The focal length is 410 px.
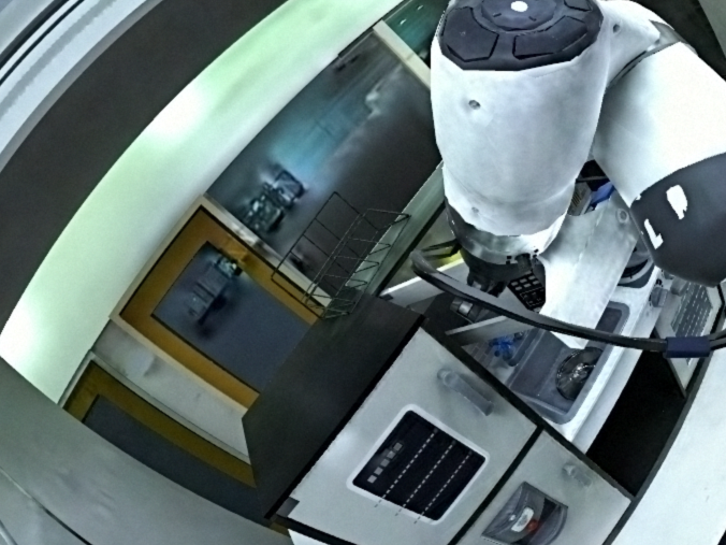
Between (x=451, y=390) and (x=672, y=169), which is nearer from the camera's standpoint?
(x=672, y=169)

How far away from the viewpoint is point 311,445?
1.423ft

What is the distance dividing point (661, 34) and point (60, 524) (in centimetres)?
107.4

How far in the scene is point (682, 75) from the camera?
13.7cm

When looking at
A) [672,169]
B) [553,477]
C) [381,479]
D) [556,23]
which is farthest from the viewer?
[553,477]

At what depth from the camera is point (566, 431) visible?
0.58 meters

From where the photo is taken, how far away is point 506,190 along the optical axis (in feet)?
0.62

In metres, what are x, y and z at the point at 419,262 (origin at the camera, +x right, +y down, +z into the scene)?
(0.024, -0.004, 0.174)

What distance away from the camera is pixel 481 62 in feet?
0.45

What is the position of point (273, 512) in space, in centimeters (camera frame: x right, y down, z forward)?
(-10.6, 27.5, 40.5)

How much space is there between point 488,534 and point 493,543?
0.137ft

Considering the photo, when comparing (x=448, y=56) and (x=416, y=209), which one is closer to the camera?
(x=448, y=56)

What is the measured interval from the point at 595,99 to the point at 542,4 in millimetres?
46

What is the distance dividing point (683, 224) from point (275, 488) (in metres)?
0.47

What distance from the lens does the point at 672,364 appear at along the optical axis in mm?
709

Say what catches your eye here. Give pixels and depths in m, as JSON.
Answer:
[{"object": "white door", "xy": [558, 493], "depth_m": 0.589}]

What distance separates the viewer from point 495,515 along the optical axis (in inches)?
21.04

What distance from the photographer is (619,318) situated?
0.66 metres
